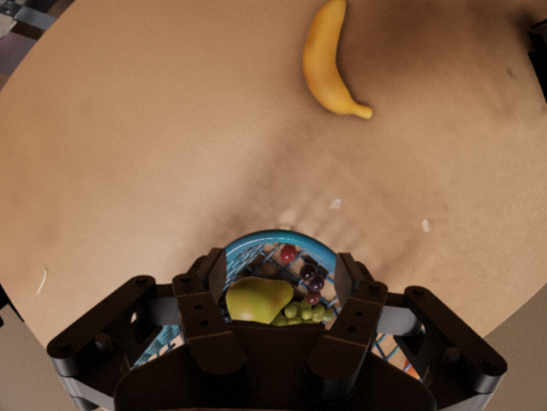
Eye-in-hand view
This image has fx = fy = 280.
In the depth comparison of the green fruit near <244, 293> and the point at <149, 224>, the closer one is the green fruit near <244, 293>.
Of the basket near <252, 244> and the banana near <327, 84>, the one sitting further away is the banana.
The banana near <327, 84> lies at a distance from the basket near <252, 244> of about 205 millimeters.
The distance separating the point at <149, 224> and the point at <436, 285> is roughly 438 millimeters.
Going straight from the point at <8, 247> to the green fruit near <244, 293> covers 527 millimeters.
